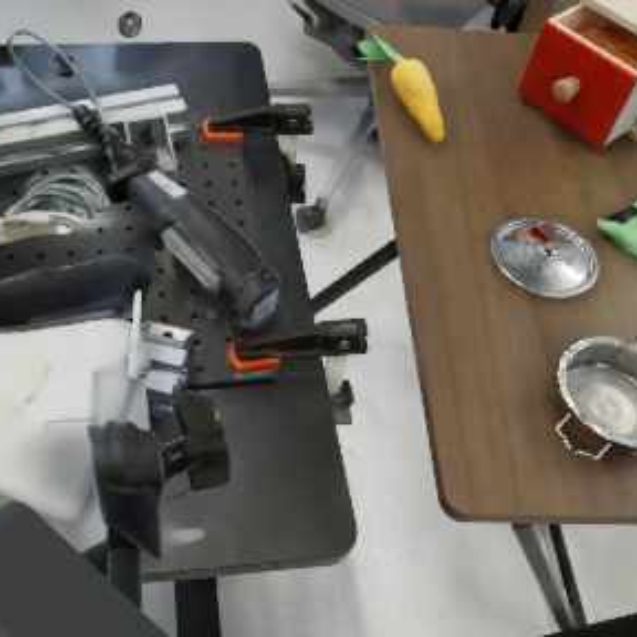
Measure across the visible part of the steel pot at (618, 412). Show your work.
True span: about 9.8 cm
Opposite edges: (617, 338), (624, 457)
Apparent span = sqrt((624 - 617)^2 + (457 - 338)^2) = 119 px
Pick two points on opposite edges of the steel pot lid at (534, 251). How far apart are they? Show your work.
True span: about 9.9 cm
Opposite edges: (495, 232), (594, 281)
Apparent span = sqrt((594 - 495)^2 + (281 - 232)^2) = 110 px
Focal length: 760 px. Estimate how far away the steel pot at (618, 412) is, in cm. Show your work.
Depth = focal length * true span / apparent span = 760 * 9.8 / 119 = 62.6 cm
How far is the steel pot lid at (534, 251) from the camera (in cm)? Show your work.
Depth = focal length * true span / apparent span = 760 * 9.9 / 110 = 68.4 cm
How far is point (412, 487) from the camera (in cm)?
133.3
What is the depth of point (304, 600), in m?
1.204
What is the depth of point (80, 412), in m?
0.427
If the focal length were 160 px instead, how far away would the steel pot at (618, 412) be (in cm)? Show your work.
Depth = focal length * true span / apparent span = 160 * 9.8 / 119 = 13.2 cm
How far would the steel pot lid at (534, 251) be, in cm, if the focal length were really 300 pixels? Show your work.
Depth = focal length * true span / apparent span = 300 * 9.9 / 110 = 27.0 cm
